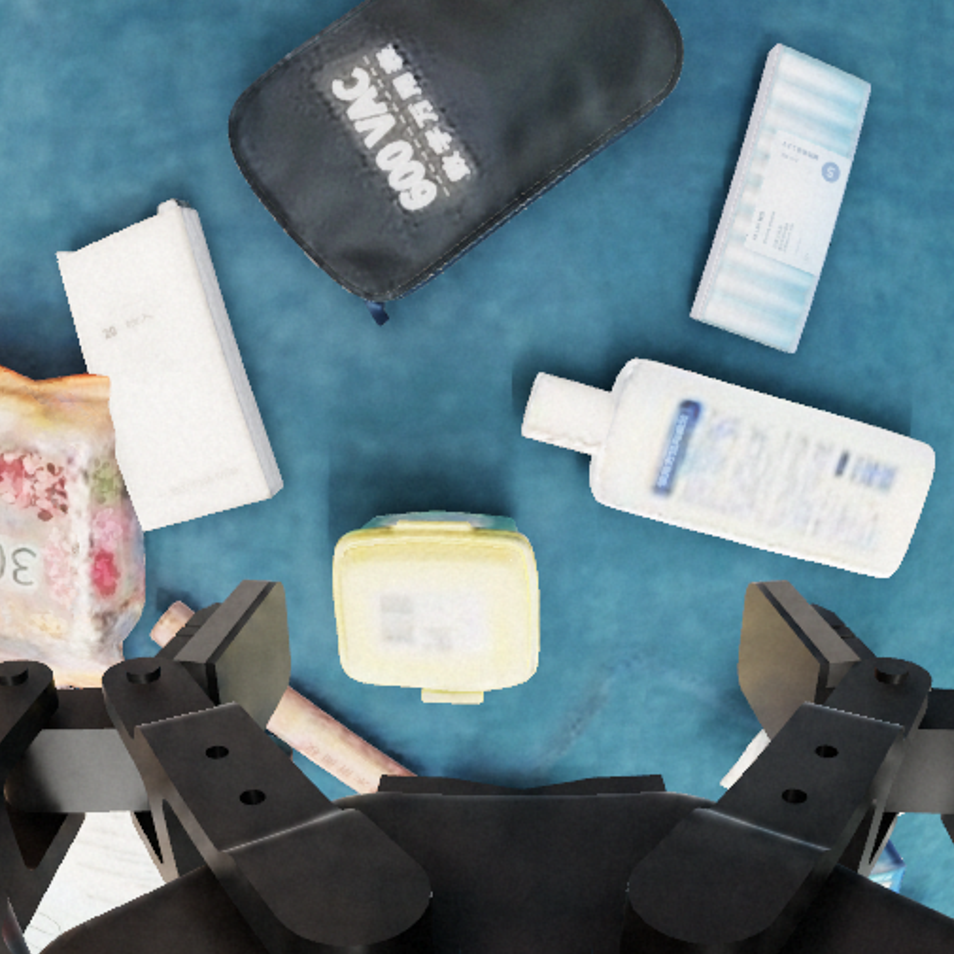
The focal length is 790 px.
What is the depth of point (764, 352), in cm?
37.5
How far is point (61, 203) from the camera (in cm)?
38.4
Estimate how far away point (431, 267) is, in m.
0.340
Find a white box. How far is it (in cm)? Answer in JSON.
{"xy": [163, 376], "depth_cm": 36.7}
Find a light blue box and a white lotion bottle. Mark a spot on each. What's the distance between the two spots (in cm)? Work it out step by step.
Light blue box: pixel (796, 191), depth ≈ 35.0 cm
White lotion bottle: pixel (679, 418), depth ≈ 34.7 cm
Offset in the image plane ≈ 12.5 cm
Depth offset = 35.0 - 34.7 = 0.3 cm
Straight-line distance = sqrt(offset in the image plane^2 + depth offset^2) = sqrt(12.5^2 + 0.3^2) = 12.5 cm
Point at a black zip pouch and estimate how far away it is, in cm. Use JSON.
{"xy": [471, 21], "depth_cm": 32.3}
